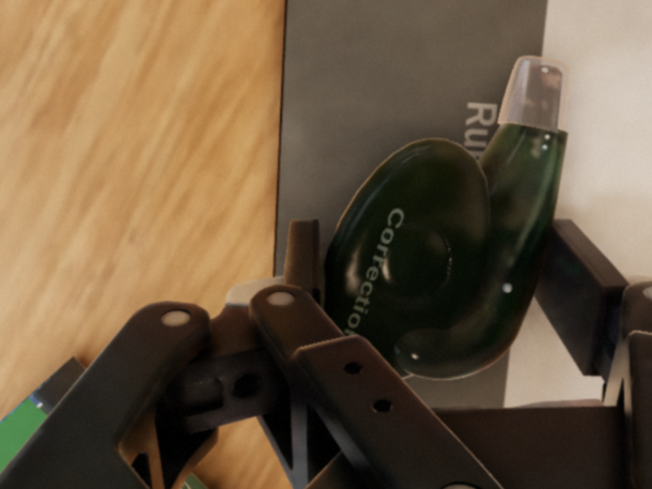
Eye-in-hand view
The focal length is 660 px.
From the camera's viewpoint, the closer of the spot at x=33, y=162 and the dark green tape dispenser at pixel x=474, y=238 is the dark green tape dispenser at pixel x=474, y=238.
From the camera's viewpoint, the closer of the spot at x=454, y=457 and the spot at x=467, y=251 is the spot at x=454, y=457.
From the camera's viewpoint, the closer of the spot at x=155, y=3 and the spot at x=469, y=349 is the spot at x=469, y=349.
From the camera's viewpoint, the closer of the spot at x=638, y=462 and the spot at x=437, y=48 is the spot at x=638, y=462.
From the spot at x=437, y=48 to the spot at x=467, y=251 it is 6 centimetres.
